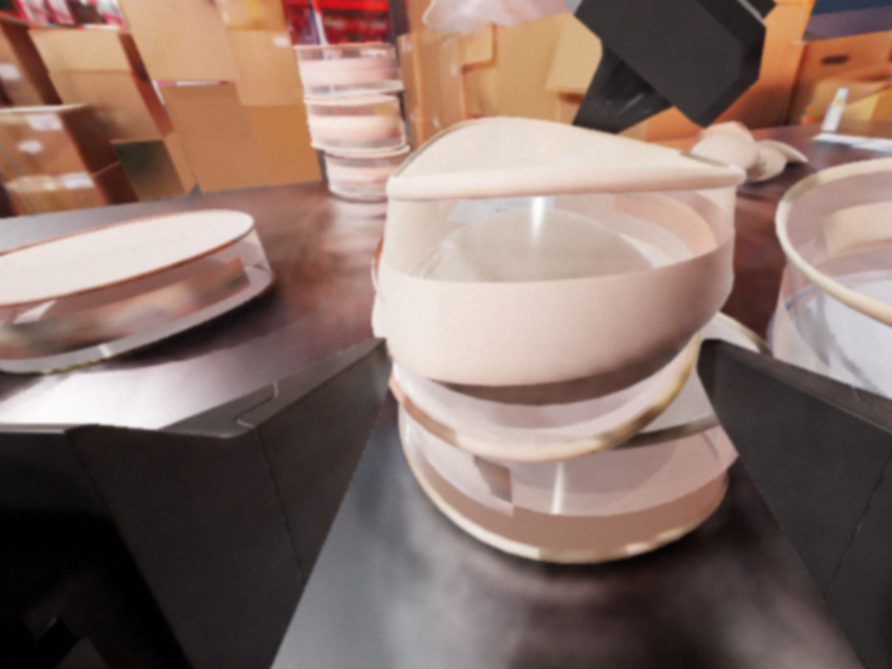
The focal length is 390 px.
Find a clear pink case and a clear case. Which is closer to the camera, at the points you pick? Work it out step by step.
Clear pink case: pixel (540, 262), depth ≈ 8.0 cm
Clear case: pixel (330, 64), depth ≈ 48.9 cm
Comparison: 8.0 < 48.9
Closer to the camera: clear pink case
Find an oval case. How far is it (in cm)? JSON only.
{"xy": [109, 298], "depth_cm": 22.5}
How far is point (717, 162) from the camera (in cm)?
15.0
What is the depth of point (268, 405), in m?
0.068
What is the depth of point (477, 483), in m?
0.132
